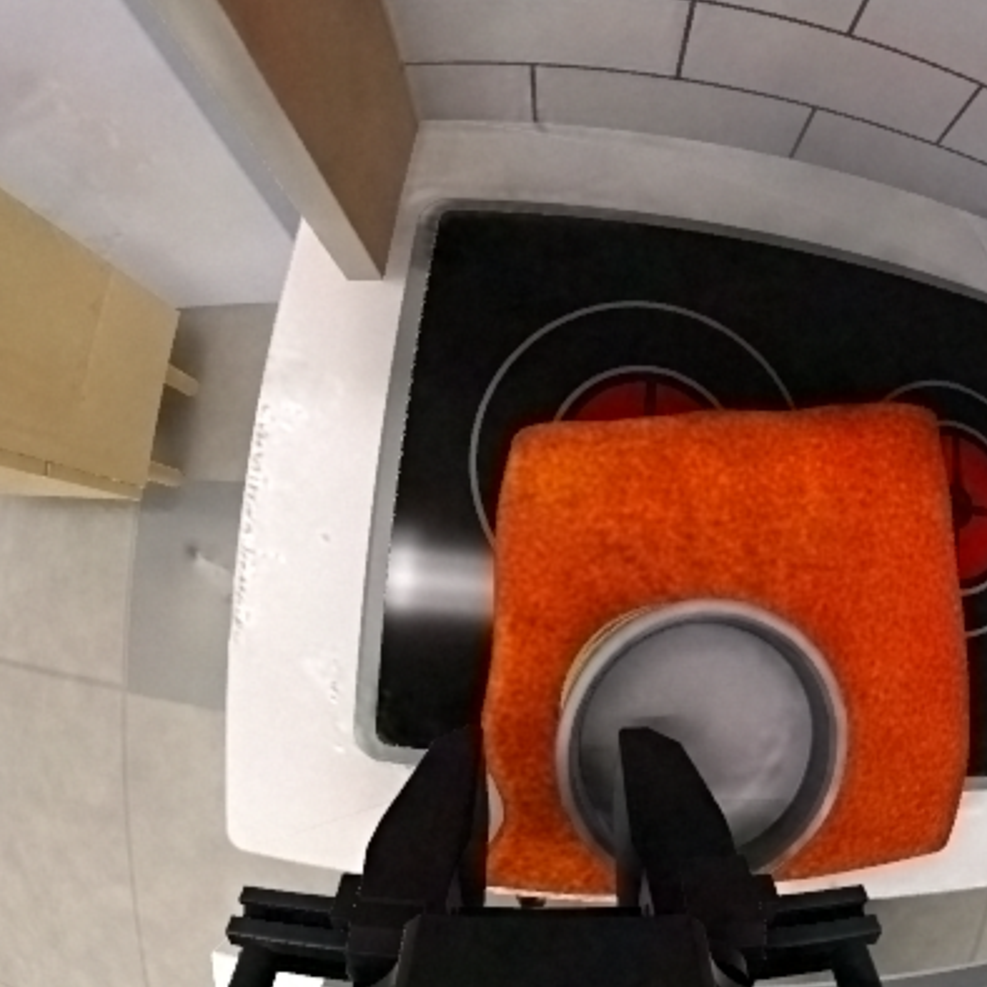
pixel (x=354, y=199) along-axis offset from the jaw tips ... 0.10 m.
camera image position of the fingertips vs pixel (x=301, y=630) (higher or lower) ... Lower.
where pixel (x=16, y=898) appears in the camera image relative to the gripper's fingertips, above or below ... Below.
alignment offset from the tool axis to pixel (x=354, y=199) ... Left: 0.06 m; up: 0.12 m.
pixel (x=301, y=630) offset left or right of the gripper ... Left: 0.08 m.
